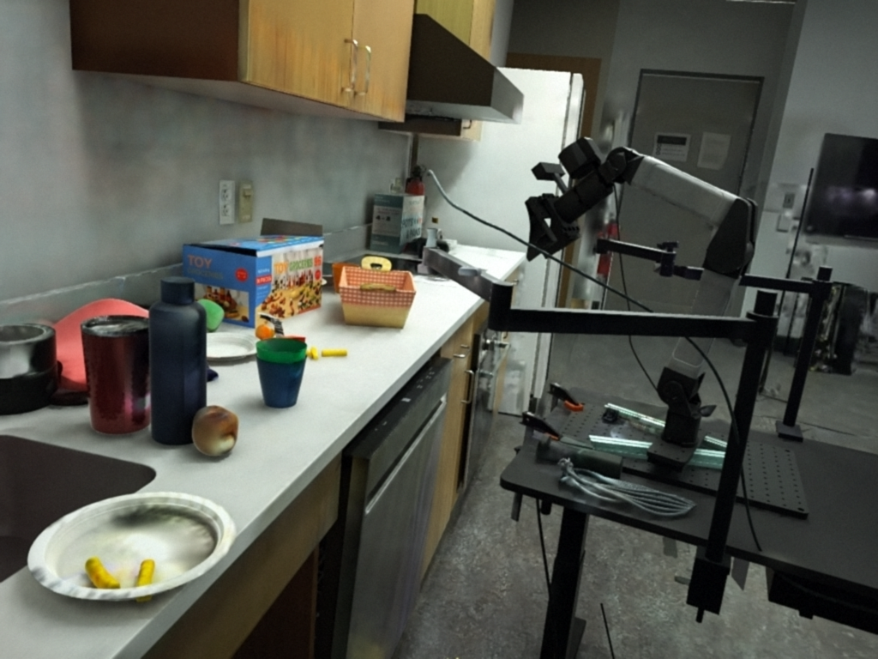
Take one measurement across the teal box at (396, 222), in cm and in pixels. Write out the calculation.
True size ≈ 26.2 cm
Endpoints: (394, 253), (399, 193)
Size in pixels = √((399 - 394)² + (253 - 193)²) = 60 px
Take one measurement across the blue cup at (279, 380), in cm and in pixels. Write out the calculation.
True size ≈ 6.4 cm
Endpoints: (259, 380), (301, 381)
Size in pixels = √((301 - 259)² + (381 - 380)²) = 42 px
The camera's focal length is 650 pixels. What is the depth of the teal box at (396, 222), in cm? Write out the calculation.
Depth = focal length · true size / size in pixels = 650 · 26.2 / 60 = 283.8 cm
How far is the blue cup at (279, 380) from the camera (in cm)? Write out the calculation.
Depth = focal length · true size / size in pixels = 650 · 6.4 / 42 = 99.0 cm
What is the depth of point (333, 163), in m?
2.350
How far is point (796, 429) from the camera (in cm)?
149.5
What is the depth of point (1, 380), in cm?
89.8
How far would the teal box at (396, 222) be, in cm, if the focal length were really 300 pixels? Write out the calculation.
Depth = focal length · true size / size in pixels = 300 · 26.2 / 60 = 131.0 cm
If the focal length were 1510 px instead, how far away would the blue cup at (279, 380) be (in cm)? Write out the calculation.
Depth = focal length · true size / size in pixels = 1510 · 6.4 / 42 = 230.1 cm
